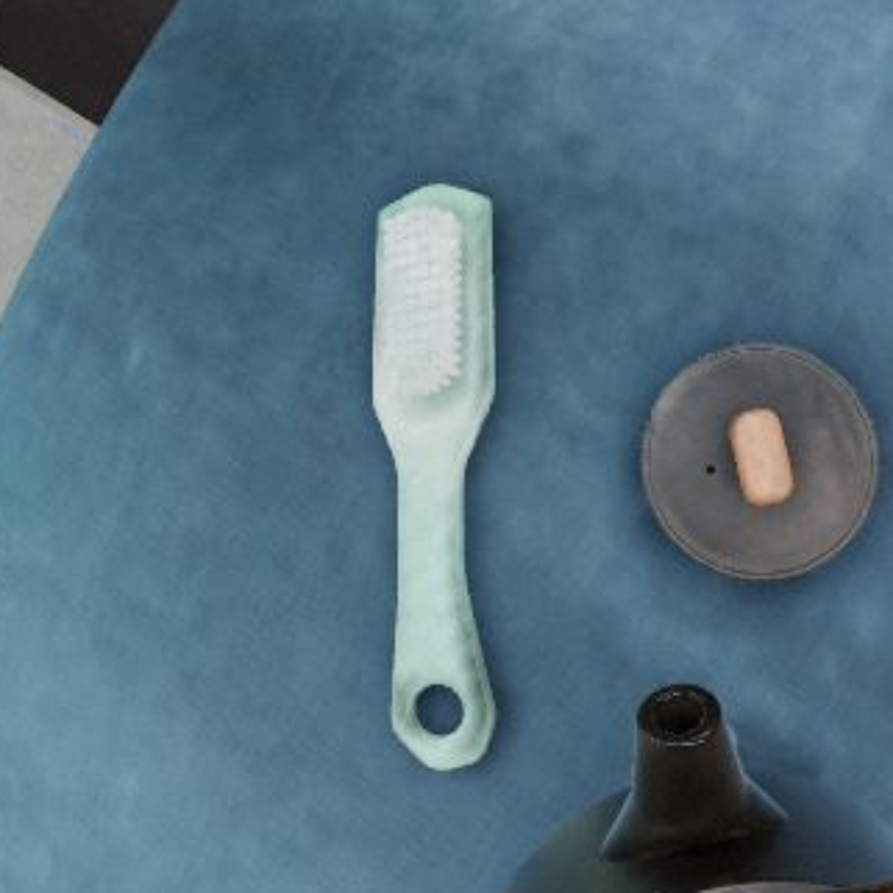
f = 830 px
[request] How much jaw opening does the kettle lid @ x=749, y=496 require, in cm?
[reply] 5.8 cm
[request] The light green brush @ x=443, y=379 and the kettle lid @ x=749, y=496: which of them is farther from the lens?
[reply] The light green brush
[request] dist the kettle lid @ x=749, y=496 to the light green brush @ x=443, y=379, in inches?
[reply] 3.4 in
